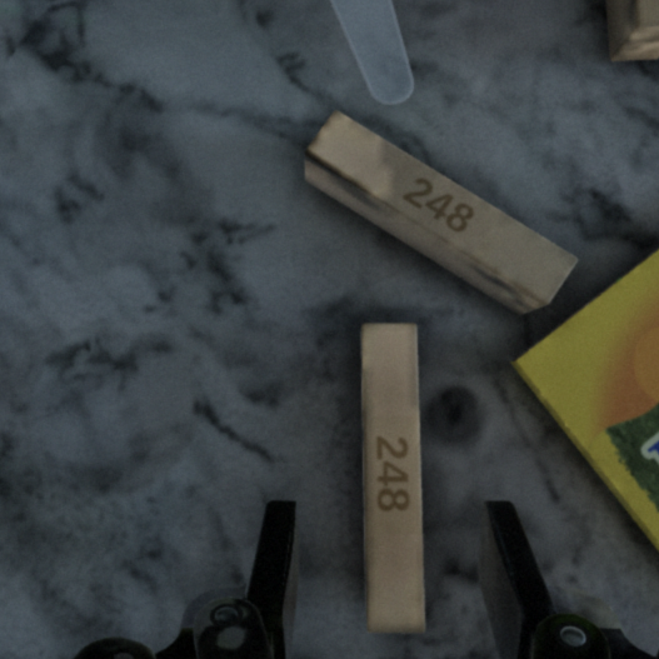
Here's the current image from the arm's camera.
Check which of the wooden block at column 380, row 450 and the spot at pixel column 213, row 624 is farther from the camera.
The wooden block at column 380, row 450
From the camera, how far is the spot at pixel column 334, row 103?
Approximately 21.7 cm
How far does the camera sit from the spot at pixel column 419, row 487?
Approximately 18.2 cm
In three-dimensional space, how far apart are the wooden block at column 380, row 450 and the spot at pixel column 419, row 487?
Approximately 1.3 cm
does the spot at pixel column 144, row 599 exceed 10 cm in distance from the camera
Yes
